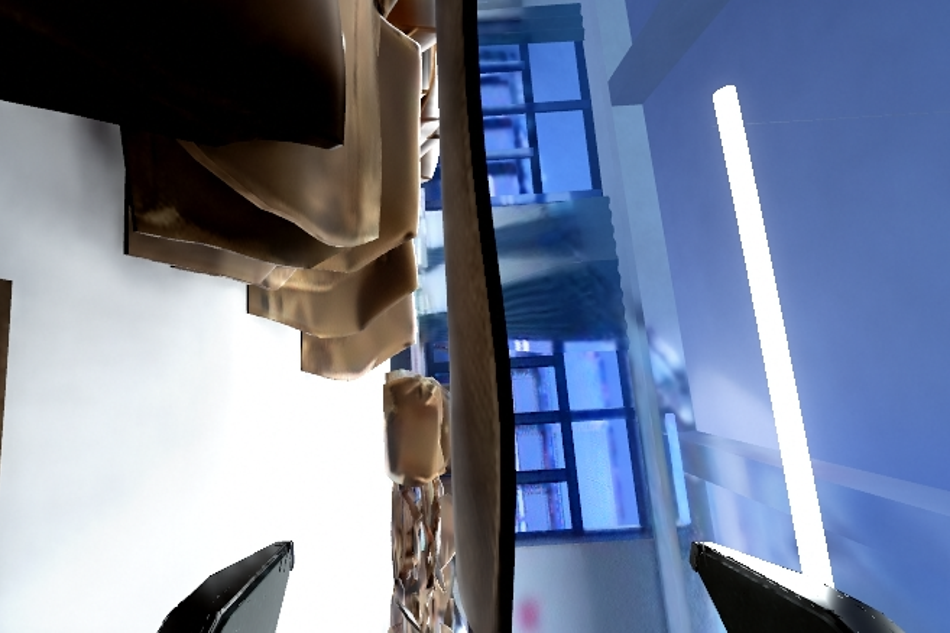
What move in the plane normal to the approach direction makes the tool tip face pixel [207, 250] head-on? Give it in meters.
0.187 left, 0.037 up
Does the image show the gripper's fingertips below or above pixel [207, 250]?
Below.
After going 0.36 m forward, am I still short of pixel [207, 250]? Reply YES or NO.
NO.
